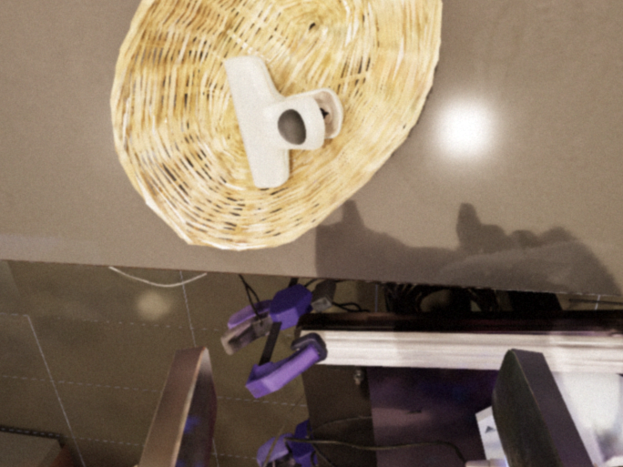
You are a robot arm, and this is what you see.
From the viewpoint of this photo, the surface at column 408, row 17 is 27.9 cm away.
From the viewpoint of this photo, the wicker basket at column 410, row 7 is 27.7 cm away.
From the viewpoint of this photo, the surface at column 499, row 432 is 11.4 cm away.
